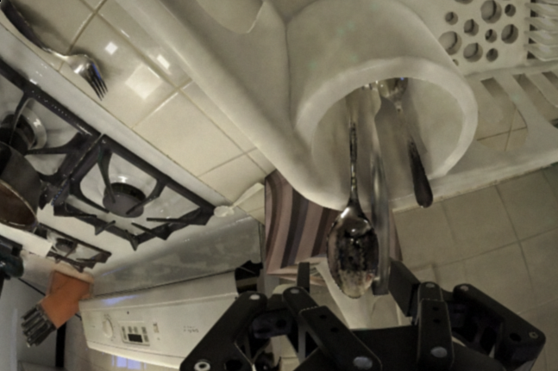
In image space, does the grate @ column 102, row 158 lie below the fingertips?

No

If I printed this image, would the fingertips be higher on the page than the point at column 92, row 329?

Yes

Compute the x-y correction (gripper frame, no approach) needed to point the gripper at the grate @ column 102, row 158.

Left by 27.2 centimetres, then up by 9.0 centimetres

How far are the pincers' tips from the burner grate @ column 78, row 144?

~32.3 centimetres

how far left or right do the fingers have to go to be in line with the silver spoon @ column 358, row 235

Right by 1.0 centimetres

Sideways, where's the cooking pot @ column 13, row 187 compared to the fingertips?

Left by 37.3 centimetres

